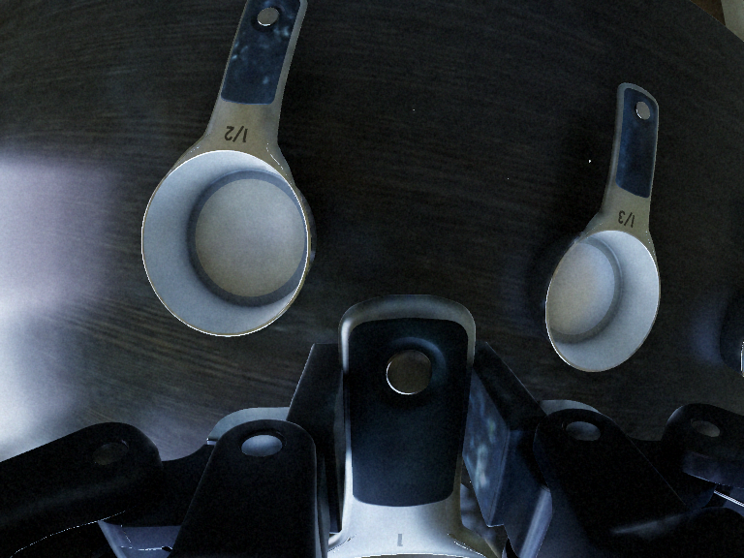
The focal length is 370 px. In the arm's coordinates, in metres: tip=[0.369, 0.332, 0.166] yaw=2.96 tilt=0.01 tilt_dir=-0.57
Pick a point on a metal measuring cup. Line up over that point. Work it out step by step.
Metal measuring cup: at (586, 319)
Where the gripper would land: (389, 300)
Gap right in the picture ≈ 0.101 m
Gap up in the picture ≈ -0.010 m
Picture right, in the arm's axes = (cos(yaw), sin(yaw)) = (cos(2.96), sin(2.96)) = (-0.984, 0.181)
Picture up, in the arm's axes = (-sin(yaw), cos(yaw)) = (-0.181, -0.984)
Move = gap right · picture right + gap up · picture up = 0.101 · (-0.984, 0.181) + (-0.010) · (-0.181, -0.984) = (-0.098, 0.028) m
New position = tip + move = (0.369, 0.332) + (-0.098, 0.028) = (0.271, 0.360) m
Length of the move = √((-0.098)² + 0.028²) = 0.102 m
Lined up before moving (within 0.02 m)? 0.102 ≥ 0.02, so no
